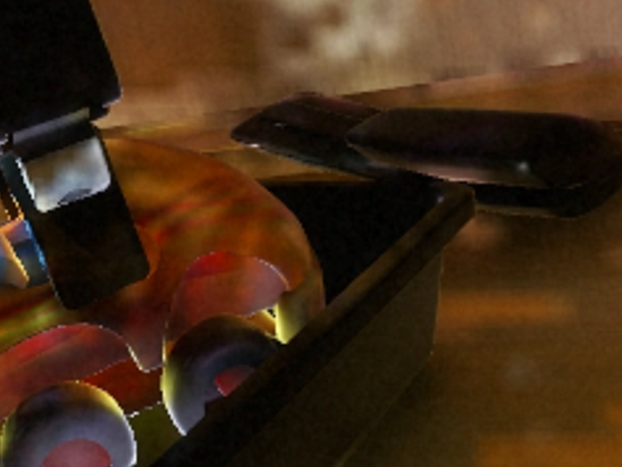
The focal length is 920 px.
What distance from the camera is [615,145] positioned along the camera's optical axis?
1.146 feet

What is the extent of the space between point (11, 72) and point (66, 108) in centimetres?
1.1

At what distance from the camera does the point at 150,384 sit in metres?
0.24

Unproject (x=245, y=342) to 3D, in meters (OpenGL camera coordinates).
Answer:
(-0.016, -0.026, -0.218)

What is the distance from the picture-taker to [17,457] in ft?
0.66

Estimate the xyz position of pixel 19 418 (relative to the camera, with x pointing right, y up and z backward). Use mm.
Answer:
(-65, -42, -205)

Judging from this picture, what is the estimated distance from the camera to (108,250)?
20.6cm

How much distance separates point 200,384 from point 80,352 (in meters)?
0.04

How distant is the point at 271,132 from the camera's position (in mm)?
447

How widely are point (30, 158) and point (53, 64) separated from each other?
0.03m

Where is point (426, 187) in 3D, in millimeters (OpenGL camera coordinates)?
(33, 13, -264)

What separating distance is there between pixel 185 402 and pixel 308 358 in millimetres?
45

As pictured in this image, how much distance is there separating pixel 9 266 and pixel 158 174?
0.145 feet

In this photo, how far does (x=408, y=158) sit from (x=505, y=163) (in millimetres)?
52

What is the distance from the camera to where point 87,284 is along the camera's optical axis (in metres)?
0.21

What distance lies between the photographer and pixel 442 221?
0.782ft

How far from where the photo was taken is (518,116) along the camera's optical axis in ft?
1.19

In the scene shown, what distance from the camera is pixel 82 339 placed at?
0.23m
